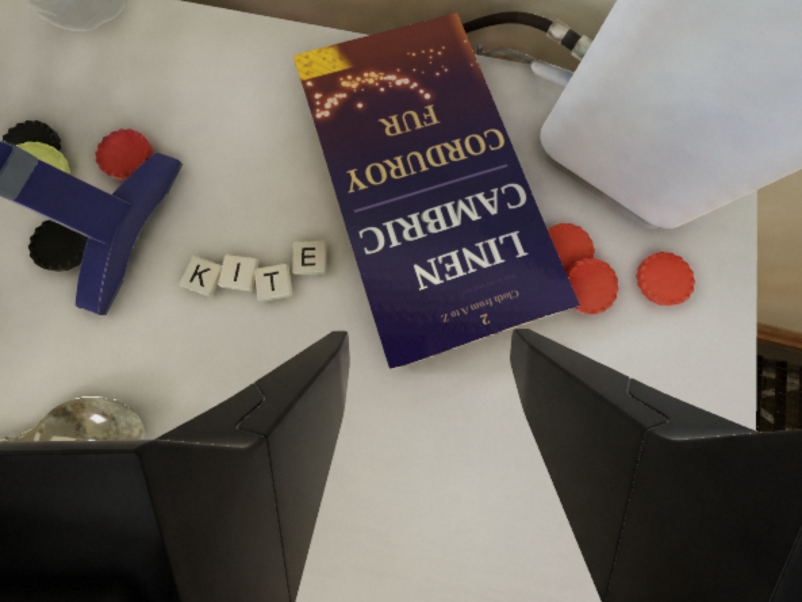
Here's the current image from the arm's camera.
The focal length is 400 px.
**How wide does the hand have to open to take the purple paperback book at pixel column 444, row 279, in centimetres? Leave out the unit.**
10.3

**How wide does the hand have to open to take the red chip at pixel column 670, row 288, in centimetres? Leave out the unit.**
3.4

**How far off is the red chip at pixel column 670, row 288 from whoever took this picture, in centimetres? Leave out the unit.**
23.5

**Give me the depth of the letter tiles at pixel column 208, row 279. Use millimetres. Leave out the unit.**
231

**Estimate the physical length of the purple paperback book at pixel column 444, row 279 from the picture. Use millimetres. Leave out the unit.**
189

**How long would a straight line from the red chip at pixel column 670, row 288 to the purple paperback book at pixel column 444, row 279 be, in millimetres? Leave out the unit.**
137

